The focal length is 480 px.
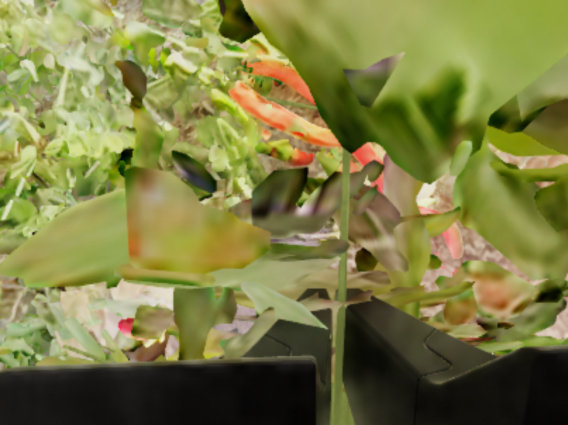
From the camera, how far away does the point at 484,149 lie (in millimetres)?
115

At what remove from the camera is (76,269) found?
0.07 metres

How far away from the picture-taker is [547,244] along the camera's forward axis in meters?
0.11

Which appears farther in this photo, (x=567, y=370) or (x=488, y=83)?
(x=488, y=83)

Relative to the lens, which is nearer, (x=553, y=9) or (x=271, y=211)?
(x=553, y=9)

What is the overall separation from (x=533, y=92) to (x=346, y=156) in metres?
0.03

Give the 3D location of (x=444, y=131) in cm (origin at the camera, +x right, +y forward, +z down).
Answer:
(2.2, 6.5, -1.1)

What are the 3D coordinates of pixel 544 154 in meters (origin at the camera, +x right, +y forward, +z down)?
(0.059, 0.106, -0.013)

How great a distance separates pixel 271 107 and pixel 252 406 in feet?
1.30

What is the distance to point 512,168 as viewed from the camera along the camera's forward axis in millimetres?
113

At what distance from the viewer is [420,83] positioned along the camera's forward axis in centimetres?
6.4

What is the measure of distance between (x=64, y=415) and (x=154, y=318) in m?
0.08

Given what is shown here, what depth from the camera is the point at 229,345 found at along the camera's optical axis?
8.5 centimetres

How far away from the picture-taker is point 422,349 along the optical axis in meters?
0.07

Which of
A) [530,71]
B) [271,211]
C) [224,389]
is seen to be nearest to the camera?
[224,389]

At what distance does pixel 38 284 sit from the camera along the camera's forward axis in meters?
0.06
